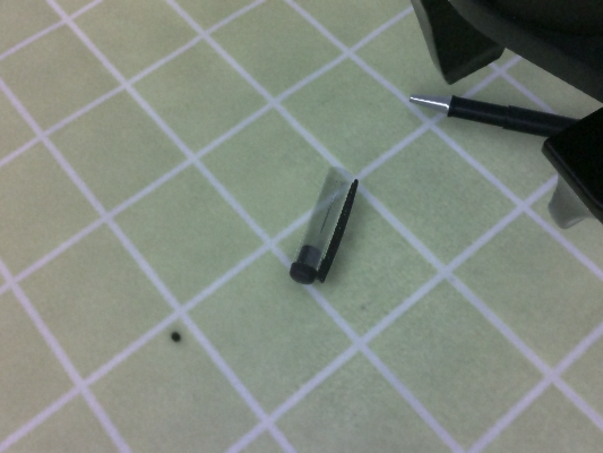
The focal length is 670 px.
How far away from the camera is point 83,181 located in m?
0.25

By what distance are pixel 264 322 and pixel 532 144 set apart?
12.2cm

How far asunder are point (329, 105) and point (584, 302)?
0.12 m

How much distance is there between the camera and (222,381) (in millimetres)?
215

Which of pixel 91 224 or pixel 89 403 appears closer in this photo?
pixel 89 403

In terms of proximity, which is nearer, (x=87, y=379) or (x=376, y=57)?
(x=87, y=379)

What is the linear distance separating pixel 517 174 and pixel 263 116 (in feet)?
0.32

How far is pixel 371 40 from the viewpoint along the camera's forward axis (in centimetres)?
27.7

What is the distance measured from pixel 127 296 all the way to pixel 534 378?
0.451ft

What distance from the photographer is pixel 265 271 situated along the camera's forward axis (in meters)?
0.23

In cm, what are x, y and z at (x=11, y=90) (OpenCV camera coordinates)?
(-11.8, -5.6, 27.1)

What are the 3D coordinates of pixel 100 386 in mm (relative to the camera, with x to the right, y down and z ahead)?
(-65, 52, 215)

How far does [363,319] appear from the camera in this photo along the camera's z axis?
0.22m

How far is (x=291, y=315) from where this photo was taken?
224mm

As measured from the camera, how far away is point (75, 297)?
22.9 cm

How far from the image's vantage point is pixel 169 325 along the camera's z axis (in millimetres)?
224

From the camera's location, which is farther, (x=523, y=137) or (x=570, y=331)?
(x=523, y=137)
